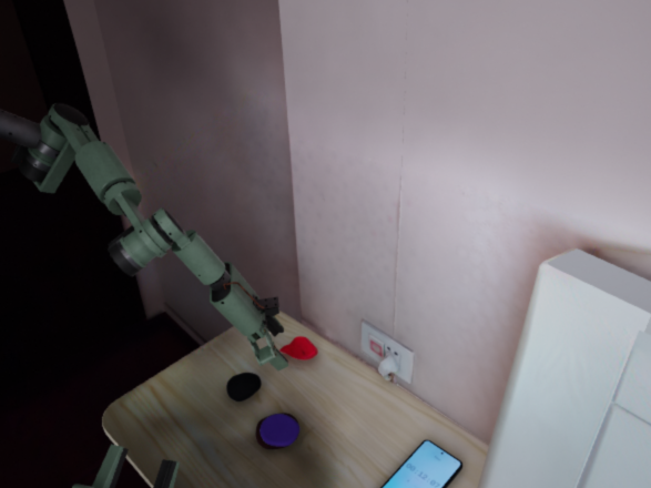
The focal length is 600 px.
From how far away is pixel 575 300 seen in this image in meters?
0.62

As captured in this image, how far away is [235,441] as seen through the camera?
1010 millimetres

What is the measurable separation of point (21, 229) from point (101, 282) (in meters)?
0.35

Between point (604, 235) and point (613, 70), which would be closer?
point (613, 70)

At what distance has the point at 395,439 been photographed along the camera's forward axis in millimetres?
998

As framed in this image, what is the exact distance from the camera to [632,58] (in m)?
0.58

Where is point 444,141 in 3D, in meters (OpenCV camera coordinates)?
(0.159, -0.138, 0.797)

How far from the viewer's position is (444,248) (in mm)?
878

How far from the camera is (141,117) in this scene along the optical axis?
69.77 inches

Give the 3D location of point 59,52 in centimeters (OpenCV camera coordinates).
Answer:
(-76.4, -54.9, 172.4)

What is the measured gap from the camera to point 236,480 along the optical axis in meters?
0.95

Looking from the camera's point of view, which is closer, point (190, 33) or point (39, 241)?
point (190, 33)

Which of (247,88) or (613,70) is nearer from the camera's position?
(613,70)

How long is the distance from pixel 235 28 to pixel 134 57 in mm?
554

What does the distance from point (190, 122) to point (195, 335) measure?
0.91 meters

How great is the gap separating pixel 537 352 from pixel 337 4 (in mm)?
534

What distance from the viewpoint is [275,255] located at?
146.6 centimetres
